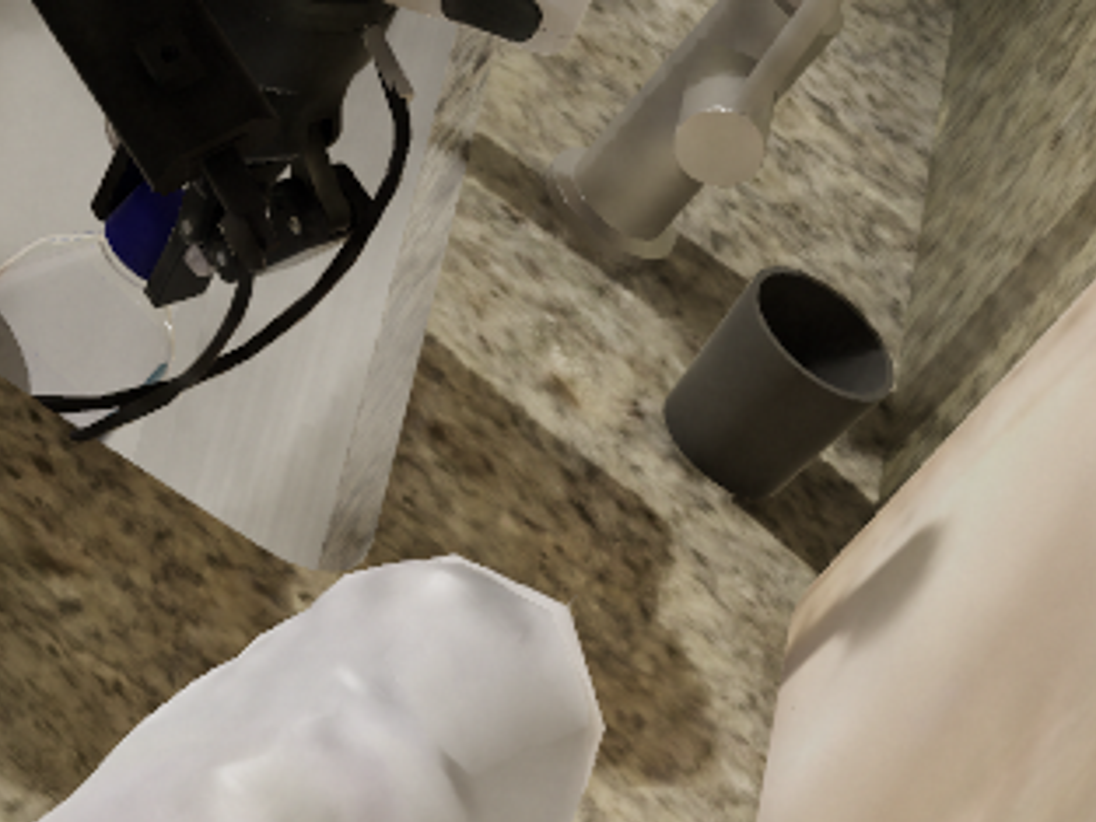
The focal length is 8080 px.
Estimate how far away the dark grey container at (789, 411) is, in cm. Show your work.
Actual size: about 7.6 cm
Edges: (691, 464), (852, 304)
Size in pixels = sqrt((852 - 691)^2 + (464 - 304)^2) = 227 px
Distance from the camera = focal length * actual size / size in pixels = 8080 * 7.6 / 227 = 270.5 cm
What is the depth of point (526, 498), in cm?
255.4
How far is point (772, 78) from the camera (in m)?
2.600
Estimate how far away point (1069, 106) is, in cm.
274.8
